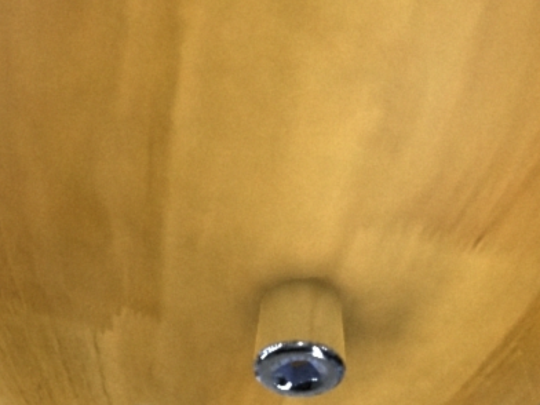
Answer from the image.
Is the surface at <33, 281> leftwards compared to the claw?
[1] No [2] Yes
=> [2]
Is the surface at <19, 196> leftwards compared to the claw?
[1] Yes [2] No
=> [1]
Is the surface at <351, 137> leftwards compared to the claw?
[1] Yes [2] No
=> [2]
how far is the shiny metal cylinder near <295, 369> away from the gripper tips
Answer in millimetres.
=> 9 millimetres
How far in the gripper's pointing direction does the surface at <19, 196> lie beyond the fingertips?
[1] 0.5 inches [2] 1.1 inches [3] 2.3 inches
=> [2]
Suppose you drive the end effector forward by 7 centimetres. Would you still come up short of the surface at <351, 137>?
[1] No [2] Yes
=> [1]
